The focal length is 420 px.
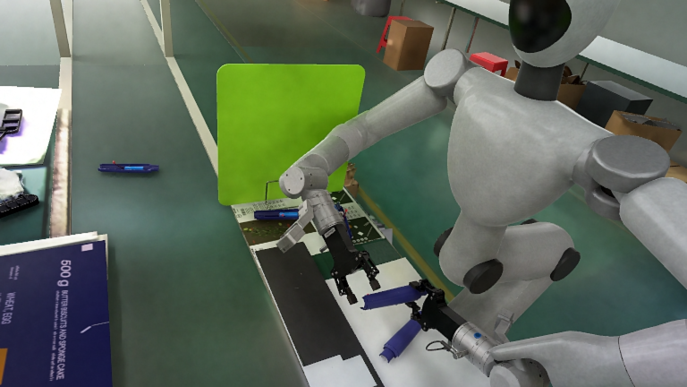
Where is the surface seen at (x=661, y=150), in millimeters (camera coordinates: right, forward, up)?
(497, 662, 68)

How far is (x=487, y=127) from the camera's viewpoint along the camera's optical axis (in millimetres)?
820

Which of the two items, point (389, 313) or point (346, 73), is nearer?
point (389, 313)

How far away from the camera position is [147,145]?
145.3cm

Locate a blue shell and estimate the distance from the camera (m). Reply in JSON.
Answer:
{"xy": [122, 169], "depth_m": 1.288}

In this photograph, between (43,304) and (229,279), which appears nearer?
(43,304)

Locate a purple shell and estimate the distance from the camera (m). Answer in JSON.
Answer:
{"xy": [389, 295], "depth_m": 0.844}

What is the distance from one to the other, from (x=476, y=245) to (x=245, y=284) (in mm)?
553

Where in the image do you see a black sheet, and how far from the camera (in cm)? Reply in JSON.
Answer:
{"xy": [328, 354], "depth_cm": 88.7}

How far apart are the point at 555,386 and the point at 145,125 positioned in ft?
4.916

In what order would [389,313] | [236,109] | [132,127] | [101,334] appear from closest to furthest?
[101,334] → [389,313] → [236,109] → [132,127]

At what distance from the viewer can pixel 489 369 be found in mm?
702

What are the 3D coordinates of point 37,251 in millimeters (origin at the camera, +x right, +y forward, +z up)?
(-687, 951, -129)

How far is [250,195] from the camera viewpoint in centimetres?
124.7

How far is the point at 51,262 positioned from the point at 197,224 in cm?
34.1

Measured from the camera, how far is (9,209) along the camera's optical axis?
1.072 m

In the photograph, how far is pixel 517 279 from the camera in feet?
3.700

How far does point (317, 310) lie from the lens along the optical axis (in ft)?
3.200

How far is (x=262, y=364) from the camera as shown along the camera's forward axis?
0.855 m

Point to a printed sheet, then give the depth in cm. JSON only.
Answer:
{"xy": [272, 233], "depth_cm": 117.3}

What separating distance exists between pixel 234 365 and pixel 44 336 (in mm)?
352
